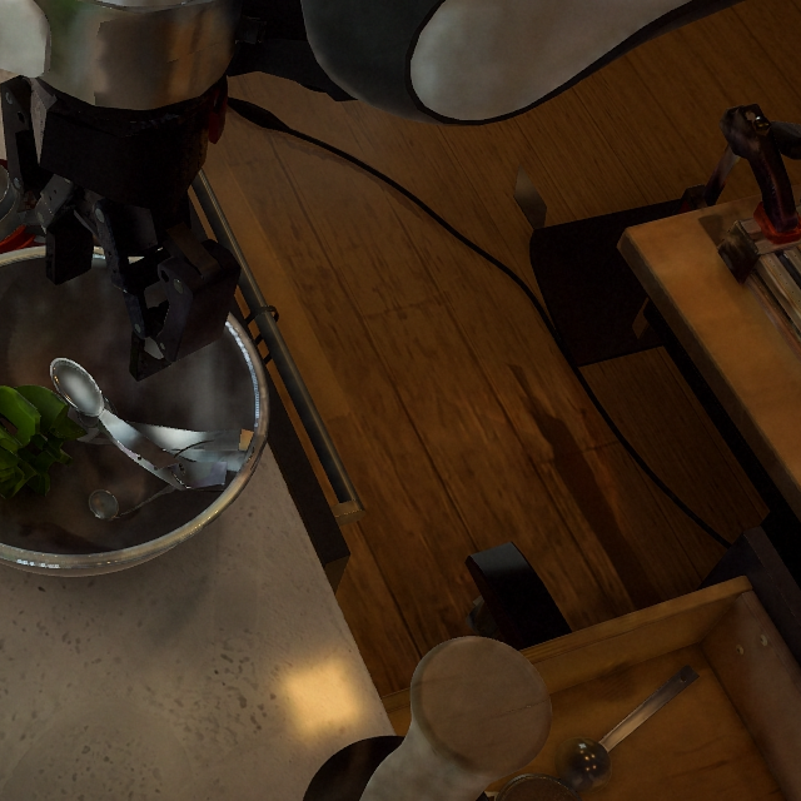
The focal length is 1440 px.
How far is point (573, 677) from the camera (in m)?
1.11
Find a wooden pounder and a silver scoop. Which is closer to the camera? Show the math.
Wooden pounder: pixel (487, 692), depth ≈ 45.3 cm
Silver scoop: pixel (581, 764), depth ≈ 107.2 cm
Comparison: 45.3 < 107.2
Closer: wooden pounder
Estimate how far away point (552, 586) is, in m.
1.88
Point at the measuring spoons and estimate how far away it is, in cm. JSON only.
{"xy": [215, 461], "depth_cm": 74.3}
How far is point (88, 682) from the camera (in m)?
0.73
